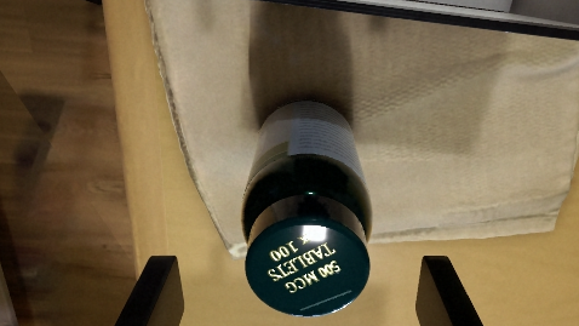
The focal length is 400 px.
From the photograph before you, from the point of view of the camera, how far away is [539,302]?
273 millimetres

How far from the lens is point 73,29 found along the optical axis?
957 millimetres

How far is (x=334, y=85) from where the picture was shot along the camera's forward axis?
0.674 ft

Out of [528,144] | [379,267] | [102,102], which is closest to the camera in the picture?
[528,144]

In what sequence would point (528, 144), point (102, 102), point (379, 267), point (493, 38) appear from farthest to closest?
point (102, 102)
point (379, 267)
point (528, 144)
point (493, 38)

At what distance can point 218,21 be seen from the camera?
195 mm

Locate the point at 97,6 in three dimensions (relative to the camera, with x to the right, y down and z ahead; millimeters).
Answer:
(-441, -360, 933)

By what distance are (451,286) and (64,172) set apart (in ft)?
3.97

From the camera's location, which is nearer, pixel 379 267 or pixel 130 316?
pixel 130 316

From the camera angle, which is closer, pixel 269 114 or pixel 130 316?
pixel 130 316

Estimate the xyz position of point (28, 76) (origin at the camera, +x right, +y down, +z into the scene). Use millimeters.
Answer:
(-643, -213, 1009)

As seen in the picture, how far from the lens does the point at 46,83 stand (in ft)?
3.33

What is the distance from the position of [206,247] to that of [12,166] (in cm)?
110.6

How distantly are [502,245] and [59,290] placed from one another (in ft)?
4.59

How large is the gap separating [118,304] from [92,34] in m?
0.84

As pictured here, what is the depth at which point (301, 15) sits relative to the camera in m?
0.19

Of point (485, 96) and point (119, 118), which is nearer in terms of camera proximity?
point (485, 96)

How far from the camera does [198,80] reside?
0.21m

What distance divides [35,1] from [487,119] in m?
1.05

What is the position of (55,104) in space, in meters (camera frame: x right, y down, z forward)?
(-0.594, -0.148, 1.038)

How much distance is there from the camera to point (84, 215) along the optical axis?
1179mm

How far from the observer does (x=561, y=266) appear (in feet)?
0.85

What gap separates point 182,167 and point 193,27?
8.1cm
